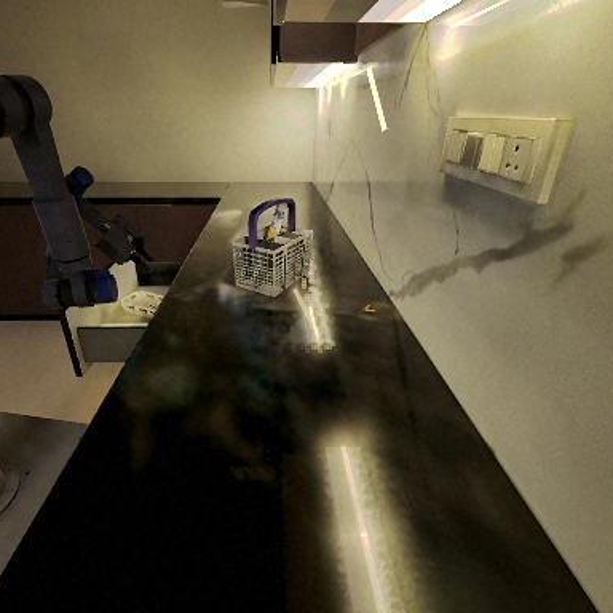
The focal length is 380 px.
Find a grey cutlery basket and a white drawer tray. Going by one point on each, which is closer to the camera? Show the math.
Grey cutlery basket: pixel (259, 272), depth ≈ 100.6 cm
White drawer tray: pixel (155, 302), depth ≈ 140.0 cm
Compare the depths: 100.6 < 140.0
Closer: grey cutlery basket
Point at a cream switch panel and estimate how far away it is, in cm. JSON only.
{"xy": [510, 147], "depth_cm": 46.3}
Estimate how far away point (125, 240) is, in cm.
110.3
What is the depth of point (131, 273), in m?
1.48
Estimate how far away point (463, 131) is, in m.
0.58
